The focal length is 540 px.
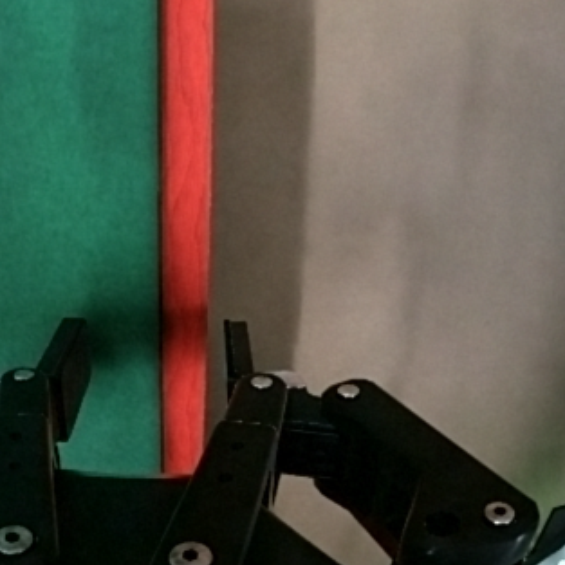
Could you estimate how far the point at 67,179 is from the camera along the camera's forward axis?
14.8cm

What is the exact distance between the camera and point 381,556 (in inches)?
13.10

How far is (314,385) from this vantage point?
27.5 cm

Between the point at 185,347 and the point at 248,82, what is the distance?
11.7 cm

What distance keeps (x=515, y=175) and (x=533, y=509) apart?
0.21m

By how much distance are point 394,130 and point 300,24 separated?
64 mm

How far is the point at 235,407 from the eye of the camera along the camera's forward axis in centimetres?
11.3

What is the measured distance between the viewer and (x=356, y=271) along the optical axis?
256mm

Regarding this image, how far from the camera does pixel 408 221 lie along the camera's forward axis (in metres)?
0.25

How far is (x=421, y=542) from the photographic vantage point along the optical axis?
77mm

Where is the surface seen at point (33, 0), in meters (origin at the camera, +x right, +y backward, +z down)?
(-0.071, -0.127, -0.081)

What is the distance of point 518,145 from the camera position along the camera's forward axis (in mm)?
248

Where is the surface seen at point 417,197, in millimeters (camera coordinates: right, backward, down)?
(65, -248, -38)

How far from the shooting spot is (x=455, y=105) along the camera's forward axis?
236 millimetres

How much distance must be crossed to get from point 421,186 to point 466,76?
0.06 metres

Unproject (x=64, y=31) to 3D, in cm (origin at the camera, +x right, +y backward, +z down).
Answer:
(-6.2, -13.2, -7.1)

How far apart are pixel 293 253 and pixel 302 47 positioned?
0.09 metres

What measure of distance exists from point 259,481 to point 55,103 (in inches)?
4.63
